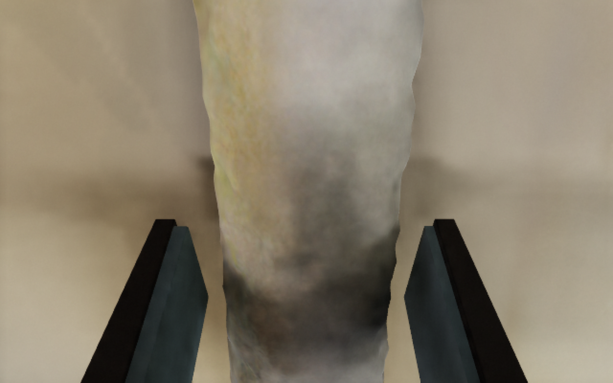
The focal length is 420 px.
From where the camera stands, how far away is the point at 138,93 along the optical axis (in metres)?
0.107

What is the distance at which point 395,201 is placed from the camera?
0.270 feet

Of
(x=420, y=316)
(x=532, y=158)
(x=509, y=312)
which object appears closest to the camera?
(x=420, y=316)

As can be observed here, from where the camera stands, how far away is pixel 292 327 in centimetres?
8.7

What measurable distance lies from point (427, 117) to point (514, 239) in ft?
0.162

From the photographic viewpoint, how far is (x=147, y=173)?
4.59 inches

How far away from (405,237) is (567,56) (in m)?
0.063

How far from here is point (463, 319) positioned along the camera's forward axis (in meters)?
0.075

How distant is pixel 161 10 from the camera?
9.9 cm

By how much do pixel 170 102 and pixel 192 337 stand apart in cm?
5.9

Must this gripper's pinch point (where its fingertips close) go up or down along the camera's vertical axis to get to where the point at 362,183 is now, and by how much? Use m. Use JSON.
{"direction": "up", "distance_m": 0.019}

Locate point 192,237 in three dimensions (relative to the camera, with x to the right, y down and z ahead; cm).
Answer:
(-3.4, 1.4, 12.6)

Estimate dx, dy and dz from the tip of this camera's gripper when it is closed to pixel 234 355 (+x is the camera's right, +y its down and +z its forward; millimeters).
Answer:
(-17, 23, 2)

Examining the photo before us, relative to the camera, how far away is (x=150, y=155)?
0.375 feet

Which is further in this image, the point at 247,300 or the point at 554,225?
the point at 554,225

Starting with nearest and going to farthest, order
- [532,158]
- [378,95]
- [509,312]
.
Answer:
[378,95], [532,158], [509,312]

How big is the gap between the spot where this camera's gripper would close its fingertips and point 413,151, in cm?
4.3

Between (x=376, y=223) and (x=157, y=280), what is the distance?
44 mm

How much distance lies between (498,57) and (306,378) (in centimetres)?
9.0

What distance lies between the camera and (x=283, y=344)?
88 mm

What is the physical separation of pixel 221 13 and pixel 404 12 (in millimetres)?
28

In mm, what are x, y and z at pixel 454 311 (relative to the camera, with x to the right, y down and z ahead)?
(27, 22, 76)

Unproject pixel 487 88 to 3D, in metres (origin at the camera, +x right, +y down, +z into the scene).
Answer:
(0.046, -0.026, 0.107)

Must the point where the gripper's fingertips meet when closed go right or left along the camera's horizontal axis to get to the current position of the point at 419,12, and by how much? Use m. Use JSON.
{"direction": "right", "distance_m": 0.019}

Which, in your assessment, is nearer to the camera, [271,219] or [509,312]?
[271,219]

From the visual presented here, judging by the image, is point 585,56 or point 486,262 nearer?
point 585,56

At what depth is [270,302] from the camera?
0.084 m
